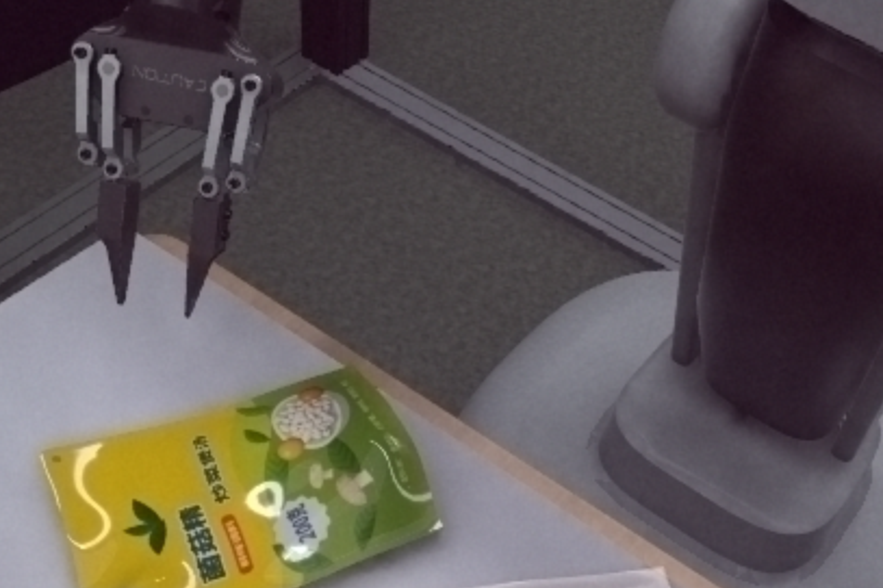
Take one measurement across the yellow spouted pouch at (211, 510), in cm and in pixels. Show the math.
Physical size ≈ 20.5 cm
Opposite edges: (72, 549), (418, 454)
Apparent size = √((418 − 72)² + (549 − 454)²) = 359 px
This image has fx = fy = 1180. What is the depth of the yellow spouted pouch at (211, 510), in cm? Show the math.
Depth = focal length × physical size / apparent size = 1180 × 20.5 / 359 = 67.4 cm
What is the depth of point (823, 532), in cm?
111.3
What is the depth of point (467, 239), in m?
1.766
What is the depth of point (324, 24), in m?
1.880
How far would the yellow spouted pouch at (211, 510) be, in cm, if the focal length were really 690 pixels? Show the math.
Depth = focal length × physical size / apparent size = 690 × 20.5 / 359 = 39.4 cm
